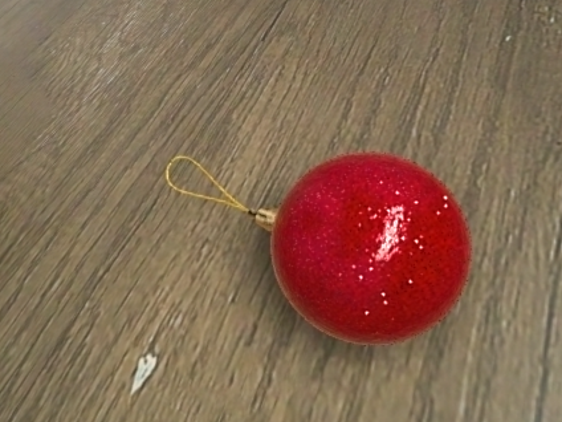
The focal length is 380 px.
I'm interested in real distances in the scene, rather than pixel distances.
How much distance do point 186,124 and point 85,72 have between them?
0.088m

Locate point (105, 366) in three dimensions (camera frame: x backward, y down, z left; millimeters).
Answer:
(-112, 47, 54)

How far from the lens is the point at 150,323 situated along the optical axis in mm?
116

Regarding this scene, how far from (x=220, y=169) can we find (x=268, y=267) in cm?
4.6

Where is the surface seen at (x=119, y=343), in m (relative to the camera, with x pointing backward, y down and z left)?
(-0.115, 0.040, 0.050)

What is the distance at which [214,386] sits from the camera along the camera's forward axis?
0.339 feet

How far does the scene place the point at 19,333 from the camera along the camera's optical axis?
0.123 metres

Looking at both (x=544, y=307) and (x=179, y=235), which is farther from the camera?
(x=179, y=235)

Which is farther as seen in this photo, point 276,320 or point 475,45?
point 475,45

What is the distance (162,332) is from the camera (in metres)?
0.114

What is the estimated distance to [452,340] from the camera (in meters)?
0.099

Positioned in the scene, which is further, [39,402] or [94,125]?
[94,125]

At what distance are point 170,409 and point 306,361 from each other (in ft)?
0.128

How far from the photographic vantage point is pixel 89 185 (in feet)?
0.505

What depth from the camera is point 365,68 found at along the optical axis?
158 millimetres

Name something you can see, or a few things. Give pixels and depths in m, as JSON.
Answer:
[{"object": "red ball ornament", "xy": [394, 222], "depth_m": 0.071}]

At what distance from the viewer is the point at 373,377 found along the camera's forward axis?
0.098m
